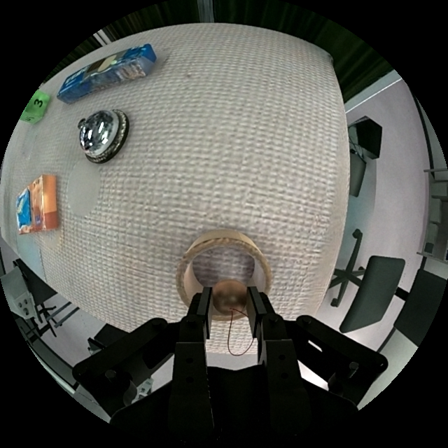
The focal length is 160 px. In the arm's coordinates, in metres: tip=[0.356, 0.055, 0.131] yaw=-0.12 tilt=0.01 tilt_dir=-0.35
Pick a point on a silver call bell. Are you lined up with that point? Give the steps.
Silver call bell: pixel (109, 127)
Where the gripper would land: (227, 265)
Error right in the picture ≈ -0.145 m
Error up in the picture ≈ 0.172 m
Picture right, in the arm's axes = (cos(yaw), sin(yaw)) = (cos(-0.12), sin(-0.12)) = (0.993, -0.120)
Picture up, in the arm's axes = (-sin(yaw), cos(yaw)) = (0.120, 0.993)
Move = error right · picture right + error up · picture up = -0.145 · (0.993, -0.120) + 0.172 · (0.120, 0.993) = (-0.123, 0.188) m
Target = tip + move = (0.356, 0.055) + (-0.123, 0.188) = (0.233, 0.243) m
Length of the move = √((-0.123)² + 0.188²) = 0.225 m
Lined up (within 0.02 m)? 0.225 ≥ 0.02, so no
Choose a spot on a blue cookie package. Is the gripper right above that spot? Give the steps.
Blue cookie package: pixel (145, 62)
Where the gripper would land: (227, 265)
Error right in the picture ≈ -0.120 m
Error up in the picture ≈ 0.294 m
Picture right, in the arm's axes = (cos(yaw), sin(yaw)) = (cos(-0.12), sin(-0.12)) = (0.993, -0.120)
Picture up, in the arm's axes = (-sin(yaw), cos(yaw)) = (0.120, 0.993)
Move = error right · picture right + error up · picture up = -0.120 · (0.993, -0.120) + 0.294 · (0.120, 0.993) = (-0.084, 0.306) m
Target = tip + move = (0.356, 0.055) + (-0.084, 0.306) = (0.272, 0.361) m
Length of the move = √((-0.084)² + 0.306²) = 0.317 m
Lined up (within 0.02 m)? 0.317 ≥ 0.02, so no
